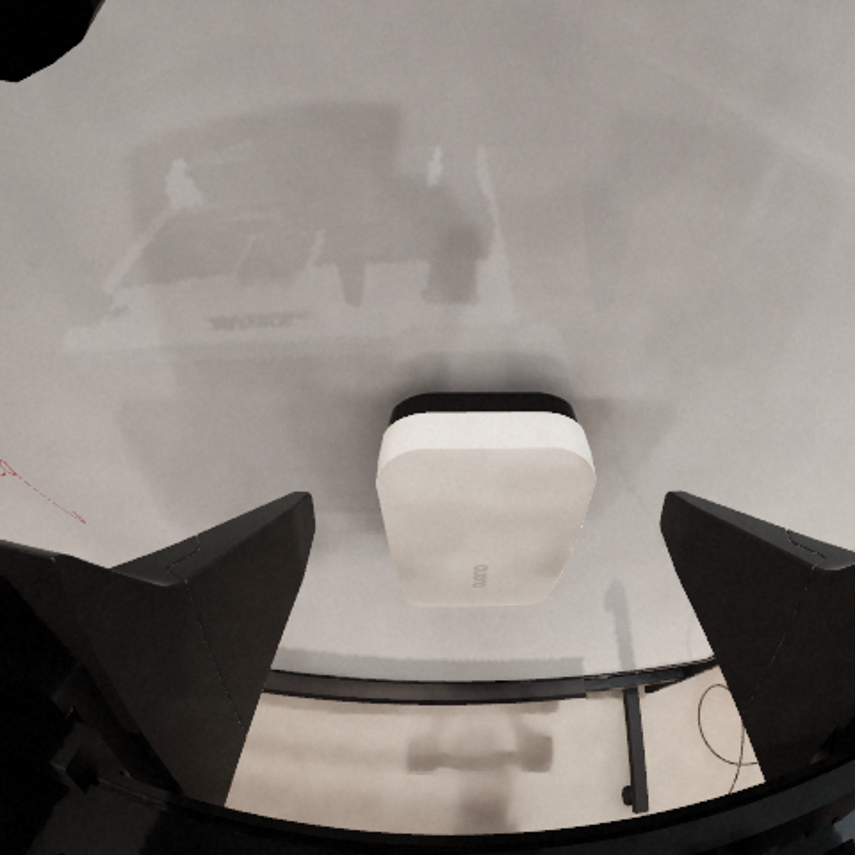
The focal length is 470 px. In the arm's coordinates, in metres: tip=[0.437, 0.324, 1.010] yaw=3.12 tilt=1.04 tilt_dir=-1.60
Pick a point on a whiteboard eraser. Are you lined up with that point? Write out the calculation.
Whiteboard eraser: pixel (481, 456)
Spot straight below the gripper: (441, 742)
Error right in the picture ~ -0.003 m
Error up in the picture ~ 0.016 m
Picture right, in the arm's axes = (cos(yaw), sin(yaw)) = (cos(3.12), sin(3.12)) = (-1.000, 0.022)
Picture up, in the arm's axes = (-sin(yaw), cos(yaw)) = (-0.022, -1.000)
Move = error right * picture right + error up * picture up = -0.003 * (-1.000, 0.022) + 0.016 * (-0.022, -1.000) = (0.003, -0.016) m
Target = tip + move = (0.437, 0.324) + (0.003, -0.016) = (0.440, 0.308) m
Distance to move = sqrt(0.003**2 + (-0.016)**2) = 0.016 m
Lined up (within 0.02 m)? 0.016 < 0.02, so yes
